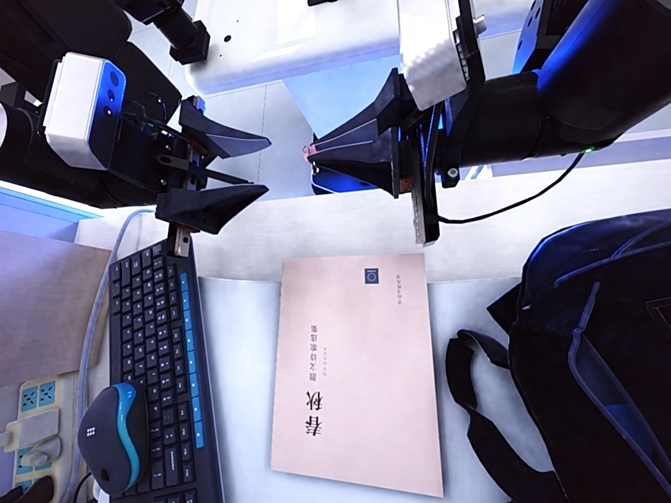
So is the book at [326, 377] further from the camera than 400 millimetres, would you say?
no
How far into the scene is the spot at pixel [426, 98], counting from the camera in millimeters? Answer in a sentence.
From the viewpoint of this photo, the spot at pixel [426, 98] is 107 millimetres away.
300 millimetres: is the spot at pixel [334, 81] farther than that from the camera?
yes
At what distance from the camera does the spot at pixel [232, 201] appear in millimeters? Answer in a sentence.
The depth of the spot at pixel [232, 201] is 236 millimetres.
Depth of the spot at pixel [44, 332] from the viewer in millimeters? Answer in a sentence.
The spot at pixel [44, 332] lies at roughly 351 millimetres from the camera.
